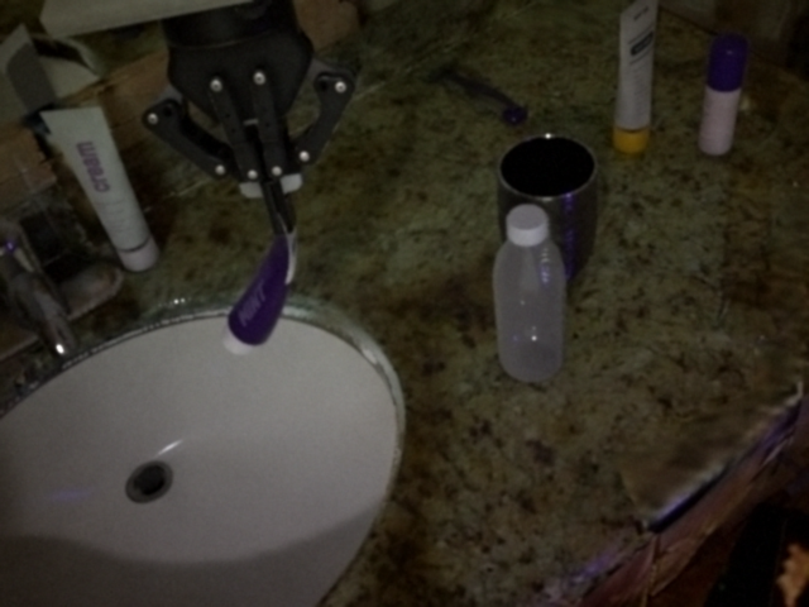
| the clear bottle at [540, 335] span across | 5.1cm. |
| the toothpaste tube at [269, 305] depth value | 60.3cm. |
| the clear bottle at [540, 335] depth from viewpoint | 68.7cm. |
